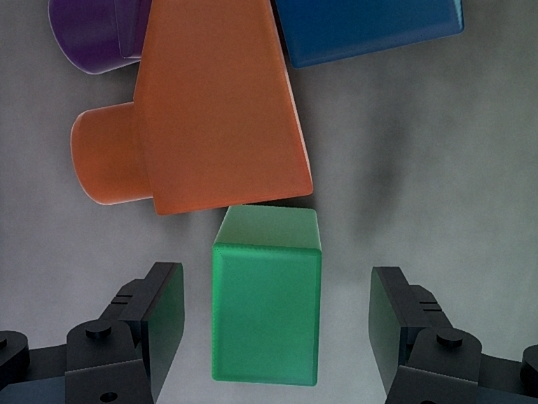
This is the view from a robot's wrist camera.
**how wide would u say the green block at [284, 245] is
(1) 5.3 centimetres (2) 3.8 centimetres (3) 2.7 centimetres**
(3) 2.7 centimetres

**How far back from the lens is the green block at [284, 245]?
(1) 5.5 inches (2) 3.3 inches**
(1) 5.5 inches

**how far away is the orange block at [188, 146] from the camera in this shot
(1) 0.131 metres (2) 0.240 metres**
(1) 0.131 metres

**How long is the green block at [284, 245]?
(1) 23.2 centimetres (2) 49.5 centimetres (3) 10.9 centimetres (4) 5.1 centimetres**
(4) 5.1 centimetres

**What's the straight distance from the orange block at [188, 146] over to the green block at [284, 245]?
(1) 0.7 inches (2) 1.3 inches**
(2) 1.3 inches

